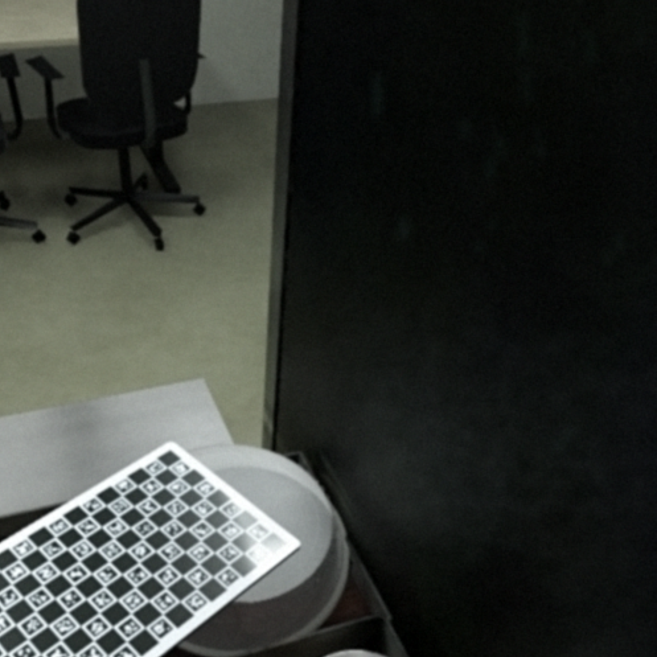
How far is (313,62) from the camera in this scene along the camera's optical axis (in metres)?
0.743

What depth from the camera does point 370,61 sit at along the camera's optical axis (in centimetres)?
64.1

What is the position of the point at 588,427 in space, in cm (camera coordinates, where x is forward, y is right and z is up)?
(46.2, 15.1, -5.8)

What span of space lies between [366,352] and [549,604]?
0.290m

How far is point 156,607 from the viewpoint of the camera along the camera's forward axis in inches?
26.47

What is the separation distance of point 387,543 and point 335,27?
0.475 meters

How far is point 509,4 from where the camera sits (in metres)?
0.476

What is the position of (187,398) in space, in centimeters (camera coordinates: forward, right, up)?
(107.4, -19.8, -9.8)

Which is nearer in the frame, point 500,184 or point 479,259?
point 500,184

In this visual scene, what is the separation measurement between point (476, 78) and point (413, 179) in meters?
0.106

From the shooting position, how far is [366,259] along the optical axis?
70.3cm

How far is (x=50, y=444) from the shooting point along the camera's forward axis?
0.974m

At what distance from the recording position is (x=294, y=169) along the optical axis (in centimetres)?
83.3

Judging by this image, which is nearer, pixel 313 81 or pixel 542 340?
pixel 542 340

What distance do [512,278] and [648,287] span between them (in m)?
0.112

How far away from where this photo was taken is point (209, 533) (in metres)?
0.748

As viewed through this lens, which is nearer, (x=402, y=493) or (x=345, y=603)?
(x=402, y=493)

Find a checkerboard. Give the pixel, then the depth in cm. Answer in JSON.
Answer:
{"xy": [152, 567], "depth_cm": 70.7}
